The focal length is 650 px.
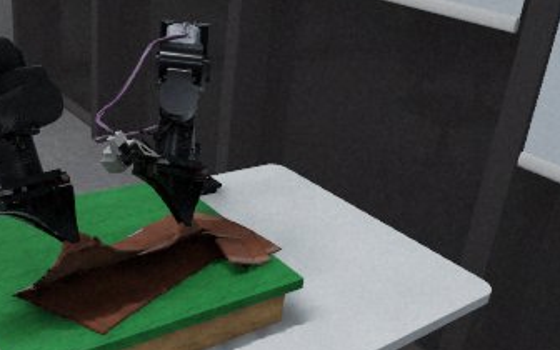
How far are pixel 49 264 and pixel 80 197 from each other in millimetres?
254

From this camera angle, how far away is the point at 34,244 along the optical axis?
3.635 feet

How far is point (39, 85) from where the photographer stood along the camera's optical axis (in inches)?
30.34

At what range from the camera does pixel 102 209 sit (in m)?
1.254

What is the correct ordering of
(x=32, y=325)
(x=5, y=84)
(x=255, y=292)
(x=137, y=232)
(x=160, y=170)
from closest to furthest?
(x=5, y=84)
(x=32, y=325)
(x=160, y=170)
(x=255, y=292)
(x=137, y=232)

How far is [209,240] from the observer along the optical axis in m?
1.179

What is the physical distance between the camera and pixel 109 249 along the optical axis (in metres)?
0.915

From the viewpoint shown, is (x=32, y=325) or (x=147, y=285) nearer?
(x=32, y=325)

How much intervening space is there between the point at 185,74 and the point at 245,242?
1.136 feet

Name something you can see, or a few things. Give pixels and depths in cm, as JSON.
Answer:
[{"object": "board", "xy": [224, 310], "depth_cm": 101.4}]

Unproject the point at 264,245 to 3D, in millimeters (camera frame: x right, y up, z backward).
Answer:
(-30, -130, -1186)

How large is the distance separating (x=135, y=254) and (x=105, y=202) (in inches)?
13.57

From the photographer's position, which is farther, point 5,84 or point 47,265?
point 47,265

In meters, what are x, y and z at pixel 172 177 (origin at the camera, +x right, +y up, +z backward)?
(-0.167, -0.004, -1.003)

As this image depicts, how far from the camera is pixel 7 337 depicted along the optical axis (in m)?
0.880

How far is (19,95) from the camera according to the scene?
0.750 meters

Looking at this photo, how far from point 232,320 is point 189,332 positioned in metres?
0.083

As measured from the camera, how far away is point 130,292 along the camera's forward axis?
1002mm
